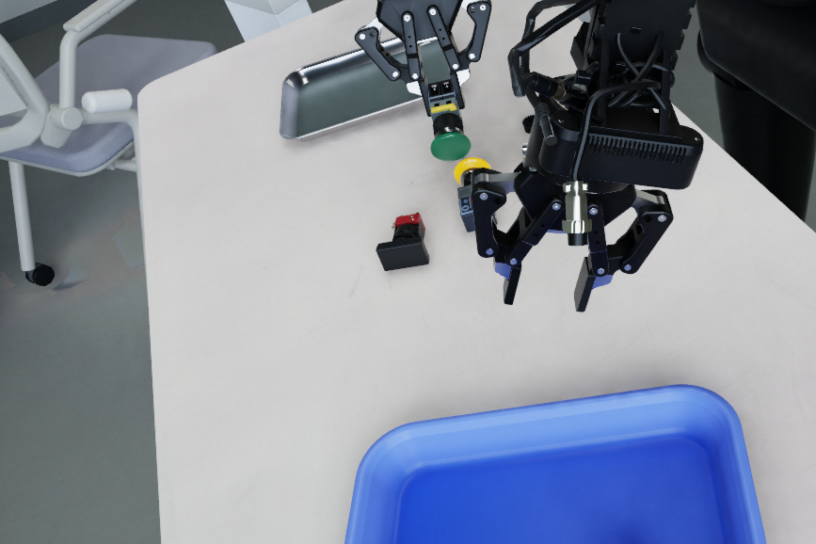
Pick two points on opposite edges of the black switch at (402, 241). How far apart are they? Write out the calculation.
Actual span ≈ 4.7 cm
Endpoints: (377, 245), (423, 238)
Apparent span = √((423 − 377)² + (245 − 238)²) = 47 px
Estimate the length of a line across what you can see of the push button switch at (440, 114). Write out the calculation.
Actual span ≈ 8.3 cm
Endpoints: (430, 83), (455, 160)
Apparent span = √((455 − 430)² + (160 − 83)²) = 81 px
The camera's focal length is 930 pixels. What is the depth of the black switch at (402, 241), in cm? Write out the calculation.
Depth = focal length × actual span / apparent span = 930 × 4.7 / 47 = 93.0 cm
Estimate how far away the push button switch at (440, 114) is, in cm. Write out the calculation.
Depth = focal length × actual span / apparent span = 930 × 8.3 / 81 = 95.3 cm
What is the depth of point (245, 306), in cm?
93.4
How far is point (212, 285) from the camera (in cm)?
97.6
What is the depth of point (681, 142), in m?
0.511
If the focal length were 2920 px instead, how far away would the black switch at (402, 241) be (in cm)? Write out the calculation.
Depth = focal length × actual span / apparent span = 2920 × 4.7 / 47 = 292.0 cm
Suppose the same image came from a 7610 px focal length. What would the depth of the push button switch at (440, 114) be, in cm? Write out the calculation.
Depth = focal length × actual span / apparent span = 7610 × 8.3 / 81 = 779.8 cm
